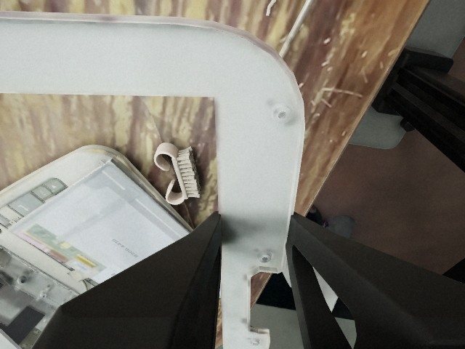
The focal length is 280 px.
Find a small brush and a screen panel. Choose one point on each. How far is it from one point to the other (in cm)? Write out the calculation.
Small brush: pixel (182, 159), depth ≈ 24.4 cm
Screen panel: pixel (82, 238), depth ≈ 29.3 cm
Difference across the image ≈ 13.9 cm
Depth difference = 29.3 − 24.4 = 4.9 cm
Straight-line distance = √(difference across the image² + depth difference²) = √(13.9² + 4.9²) = 14.7 cm
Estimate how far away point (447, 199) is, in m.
1.309
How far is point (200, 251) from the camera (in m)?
0.065
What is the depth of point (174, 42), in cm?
7.0
